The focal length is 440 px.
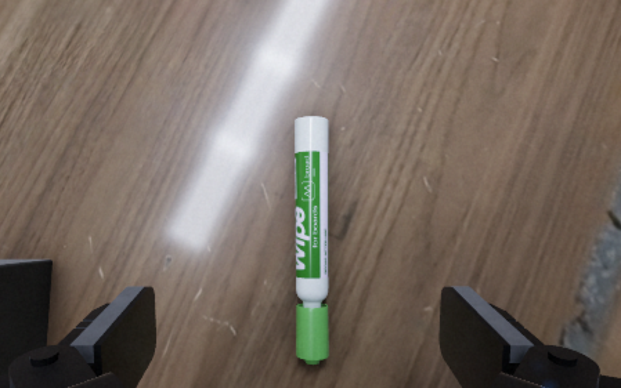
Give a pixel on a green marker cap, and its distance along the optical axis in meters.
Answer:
(313, 321), 0.217 meters

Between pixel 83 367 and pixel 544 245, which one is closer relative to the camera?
pixel 83 367

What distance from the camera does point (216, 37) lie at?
0.802 ft

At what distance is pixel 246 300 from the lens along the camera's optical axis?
0.762ft

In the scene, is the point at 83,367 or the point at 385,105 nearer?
the point at 83,367

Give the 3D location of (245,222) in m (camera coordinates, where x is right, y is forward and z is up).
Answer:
(-0.035, 0.236, -0.016)

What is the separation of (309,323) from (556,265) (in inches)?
5.40

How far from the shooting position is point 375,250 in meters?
0.239

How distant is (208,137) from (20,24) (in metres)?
0.128

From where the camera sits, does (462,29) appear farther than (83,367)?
Yes

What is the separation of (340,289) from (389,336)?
35 mm

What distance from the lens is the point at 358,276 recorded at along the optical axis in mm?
237

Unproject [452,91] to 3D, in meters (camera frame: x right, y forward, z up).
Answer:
(0.080, 0.249, 0.058)

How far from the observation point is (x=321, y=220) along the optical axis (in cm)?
22.2

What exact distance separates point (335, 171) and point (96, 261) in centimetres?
13.7

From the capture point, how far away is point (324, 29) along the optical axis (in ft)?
0.815

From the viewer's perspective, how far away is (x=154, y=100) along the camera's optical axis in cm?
23.9

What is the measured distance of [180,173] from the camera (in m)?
0.236
